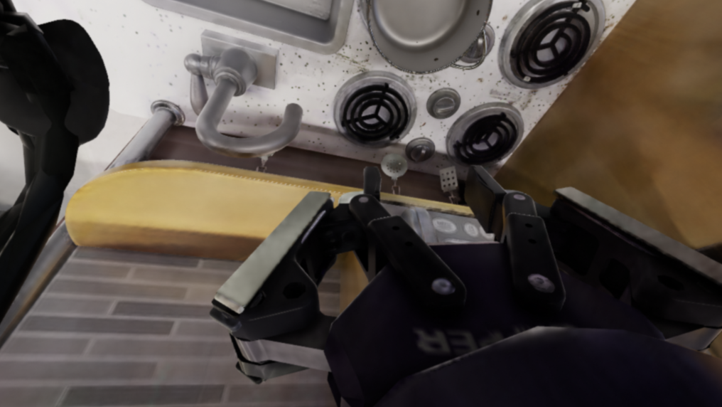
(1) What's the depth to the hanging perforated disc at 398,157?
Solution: Maybe 460 mm.
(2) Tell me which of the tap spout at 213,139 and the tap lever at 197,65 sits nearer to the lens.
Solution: It's the tap spout.
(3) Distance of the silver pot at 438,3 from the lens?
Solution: Estimated at 336 mm.
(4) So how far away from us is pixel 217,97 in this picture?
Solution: Its depth is about 322 mm.
